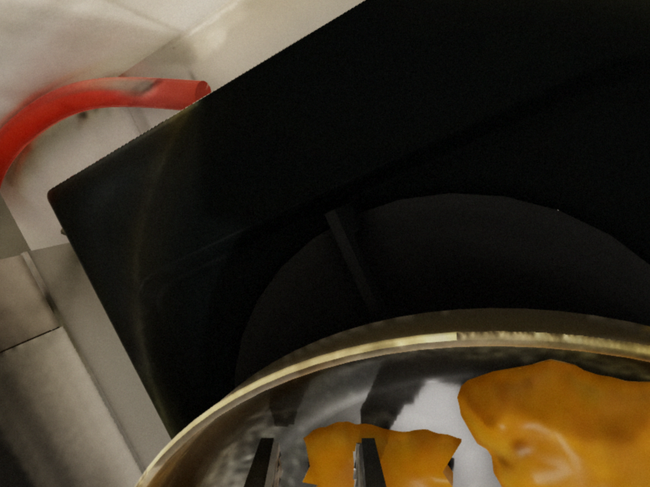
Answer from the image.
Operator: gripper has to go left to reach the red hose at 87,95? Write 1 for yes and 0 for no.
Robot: 1
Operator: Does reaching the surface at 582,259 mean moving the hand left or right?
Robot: Right
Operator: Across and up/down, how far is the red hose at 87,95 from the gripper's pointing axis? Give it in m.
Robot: 0.144 metres left and 0.130 metres up
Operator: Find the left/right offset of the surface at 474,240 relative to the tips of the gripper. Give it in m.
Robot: 0.059 metres right
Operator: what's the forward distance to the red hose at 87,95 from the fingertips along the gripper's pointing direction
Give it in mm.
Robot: 159 millimetres
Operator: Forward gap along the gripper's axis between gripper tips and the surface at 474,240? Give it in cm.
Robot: 3.5 centimetres
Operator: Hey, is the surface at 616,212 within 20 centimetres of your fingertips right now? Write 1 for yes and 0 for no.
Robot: 1
